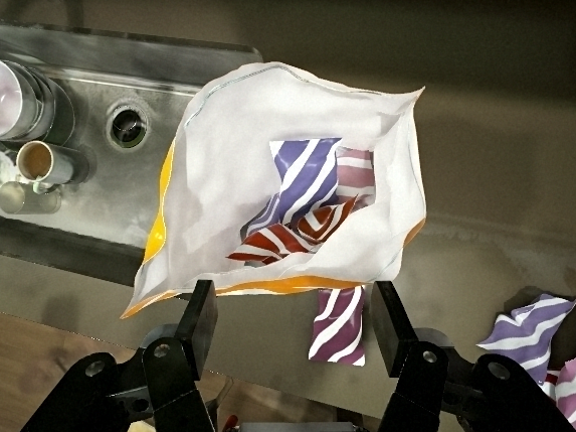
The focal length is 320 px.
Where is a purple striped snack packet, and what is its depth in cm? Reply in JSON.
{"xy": [528, 328], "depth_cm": 37.4}
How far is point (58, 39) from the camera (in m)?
0.584
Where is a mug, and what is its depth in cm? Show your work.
Position in the image: (47, 165)
Edges: (45, 193), (57, 146)
Size in the image = sqrt((57 - 45)**2 + (193 - 146)**2) = 49 px
Actual size ~ 11.0 cm
Distance = focal length * actual size / size in the image = 320 * 11.0 / 49 = 71.8 cm
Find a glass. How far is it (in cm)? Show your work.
Position in the image: (18, 193)
Edges: (29, 184), (29, 214)
Size in the image = 214 - 184 = 30 px
Actual size ~ 6.5 cm
Distance = focal length * actual size / size in the image = 320 * 6.5 / 30 = 69.3 cm
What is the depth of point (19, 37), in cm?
60.9
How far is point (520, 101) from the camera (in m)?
0.411
